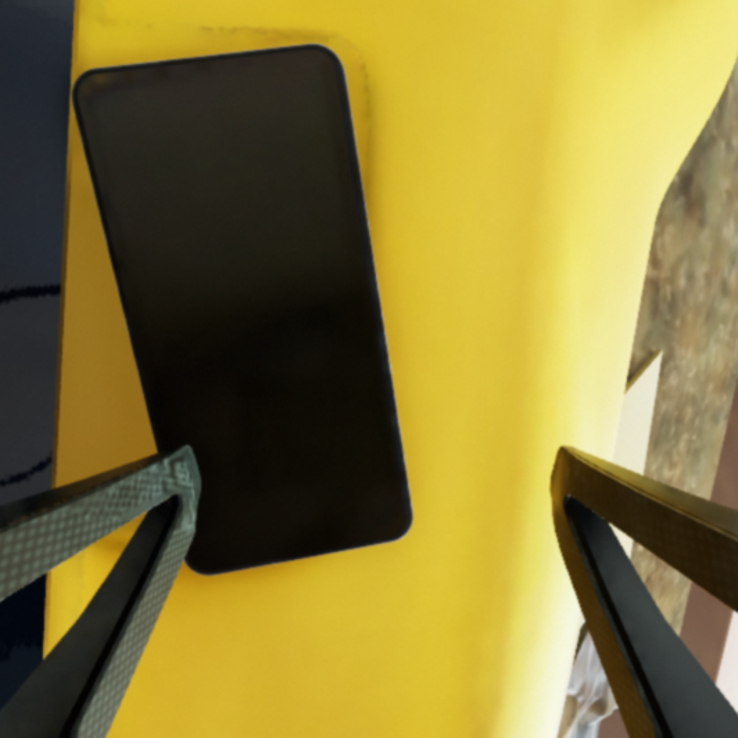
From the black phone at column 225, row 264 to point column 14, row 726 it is 10.5 cm.
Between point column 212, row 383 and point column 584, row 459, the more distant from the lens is point column 212, row 383.
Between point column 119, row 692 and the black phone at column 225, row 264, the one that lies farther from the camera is the black phone at column 225, row 264.
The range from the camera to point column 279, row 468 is 11.7 cm.
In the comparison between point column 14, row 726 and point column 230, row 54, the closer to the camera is point column 14, row 726.
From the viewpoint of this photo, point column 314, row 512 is 11.9 cm away.
